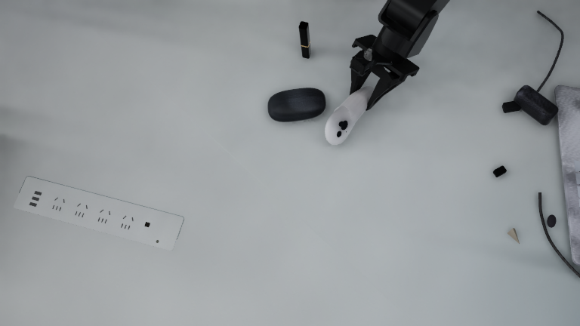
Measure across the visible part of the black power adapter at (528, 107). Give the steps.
Physical span ≈ 7.1 cm
Edges: (514, 97), (549, 123)
Span in pixels = sqrt((549 - 514)^2 + (123 - 97)^2) = 44 px
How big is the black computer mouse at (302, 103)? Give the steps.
Physical span ≈ 10.3 cm
Edges: (267, 109), (326, 100)
Span in pixels = sqrt((326 - 267)^2 + (109 - 100)^2) = 60 px
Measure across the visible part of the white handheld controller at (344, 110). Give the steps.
Physical span ≈ 3.9 cm
Edges: (338, 106), (357, 119)
Span in pixels = sqrt((357 - 338)^2 + (119 - 106)^2) = 23 px
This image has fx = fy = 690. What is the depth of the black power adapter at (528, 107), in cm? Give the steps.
Distance from the camera = focal length * physical span / span in pixels = 690 * 7.1 / 44 = 111.3 cm
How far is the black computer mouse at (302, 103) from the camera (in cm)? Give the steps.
Distance from the camera = focal length * physical span / span in pixels = 690 * 10.3 / 60 = 118.5 cm
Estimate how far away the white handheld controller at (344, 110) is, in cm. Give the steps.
Distance from the camera = focal length * physical span / span in pixels = 690 * 3.9 / 23 = 117.0 cm
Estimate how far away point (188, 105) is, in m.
1.23
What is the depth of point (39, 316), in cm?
110.8
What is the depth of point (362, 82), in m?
1.17
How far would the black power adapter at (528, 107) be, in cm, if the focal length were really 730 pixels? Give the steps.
Distance from the camera = focal length * physical span / span in pixels = 730 * 7.1 / 44 = 117.8 cm
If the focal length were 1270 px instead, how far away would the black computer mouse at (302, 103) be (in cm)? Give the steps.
Distance from the camera = focal length * physical span / span in pixels = 1270 * 10.3 / 60 = 218.0 cm
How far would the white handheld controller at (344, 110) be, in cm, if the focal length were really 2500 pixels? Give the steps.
Distance from the camera = focal length * physical span / span in pixels = 2500 * 3.9 / 23 = 423.9 cm
